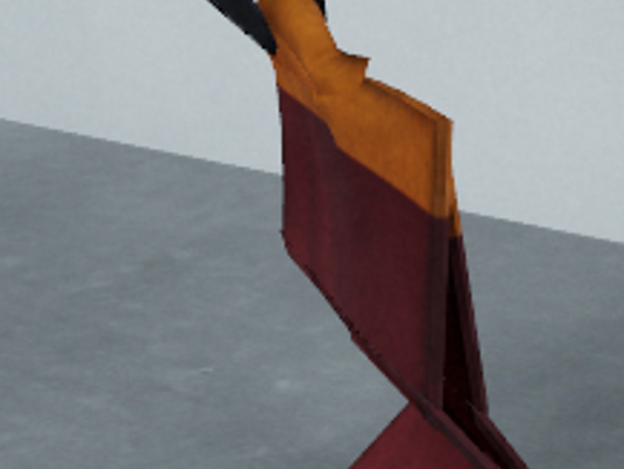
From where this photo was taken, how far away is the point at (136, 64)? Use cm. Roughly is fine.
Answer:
98 cm.
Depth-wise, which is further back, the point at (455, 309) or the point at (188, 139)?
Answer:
The point at (188, 139).
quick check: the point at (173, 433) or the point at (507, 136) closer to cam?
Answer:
The point at (173, 433).
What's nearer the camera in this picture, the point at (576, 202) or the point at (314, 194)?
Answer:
The point at (314, 194).
